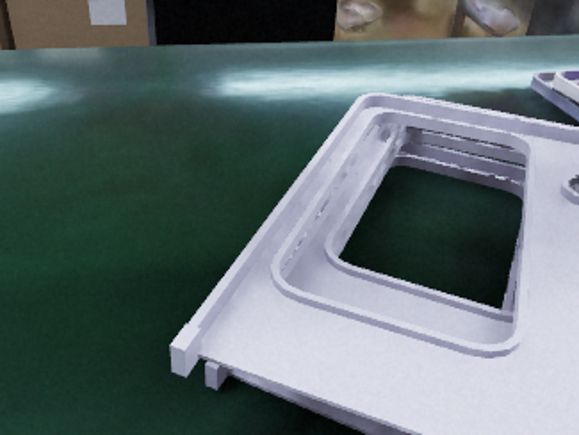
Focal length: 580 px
**Which sits closer to the camera, the spot at (547,359) or the spot at (104,113), in this frame?**
spot at (547,359)

**Which sits closer to the camera, the spot at (273,50) or the spot at (61,418), in this frame?**
spot at (61,418)

**Which sits closer to the camera, the spot at (542,98) or the spot at (289,369), in this frame?**
spot at (289,369)

